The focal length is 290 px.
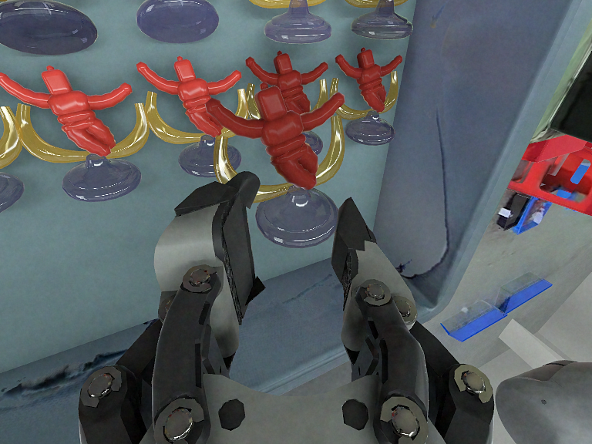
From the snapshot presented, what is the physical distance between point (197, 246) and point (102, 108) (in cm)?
11.3

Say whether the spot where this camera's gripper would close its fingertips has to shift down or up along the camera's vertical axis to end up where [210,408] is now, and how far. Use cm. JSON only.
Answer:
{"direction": "down", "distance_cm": 4.4}

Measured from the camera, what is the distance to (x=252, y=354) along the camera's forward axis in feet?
0.777

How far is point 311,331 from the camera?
253 millimetres

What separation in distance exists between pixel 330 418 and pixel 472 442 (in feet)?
0.106

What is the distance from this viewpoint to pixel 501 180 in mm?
190

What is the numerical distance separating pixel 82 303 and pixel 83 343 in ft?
0.157

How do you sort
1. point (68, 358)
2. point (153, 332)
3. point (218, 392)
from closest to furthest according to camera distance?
point (218, 392), point (153, 332), point (68, 358)

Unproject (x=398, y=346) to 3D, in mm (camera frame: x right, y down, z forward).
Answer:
(23, 28, 65)

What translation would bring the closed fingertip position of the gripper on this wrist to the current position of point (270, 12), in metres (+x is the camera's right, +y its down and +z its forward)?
(-0.015, -0.116, 0.034)

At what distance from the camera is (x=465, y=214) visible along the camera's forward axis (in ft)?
0.703

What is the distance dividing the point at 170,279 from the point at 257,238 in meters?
0.171

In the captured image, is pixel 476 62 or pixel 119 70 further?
pixel 476 62

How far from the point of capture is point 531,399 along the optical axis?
0.349 m

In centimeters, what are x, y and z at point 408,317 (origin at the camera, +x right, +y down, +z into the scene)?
(3.3, 2.8, 8.6)

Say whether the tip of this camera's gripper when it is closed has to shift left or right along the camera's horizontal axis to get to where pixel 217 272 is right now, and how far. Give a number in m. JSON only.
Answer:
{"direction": "left", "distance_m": 0.024}

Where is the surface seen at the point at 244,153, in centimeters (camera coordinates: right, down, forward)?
(-3.7, -5.0, 20.8)

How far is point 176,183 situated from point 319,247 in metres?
0.158

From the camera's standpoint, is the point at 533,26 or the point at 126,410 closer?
the point at 126,410

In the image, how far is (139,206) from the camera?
0.198m

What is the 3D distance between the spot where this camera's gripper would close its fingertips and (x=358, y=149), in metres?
0.142

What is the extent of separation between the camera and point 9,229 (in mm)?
172

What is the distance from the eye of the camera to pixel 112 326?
24.6cm

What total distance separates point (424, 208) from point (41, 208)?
10.74 inches

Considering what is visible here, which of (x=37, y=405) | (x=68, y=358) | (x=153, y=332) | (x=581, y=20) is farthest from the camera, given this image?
(x=68, y=358)

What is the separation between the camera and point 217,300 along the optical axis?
0.081m

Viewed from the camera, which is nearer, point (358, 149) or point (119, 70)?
point (119, 70)
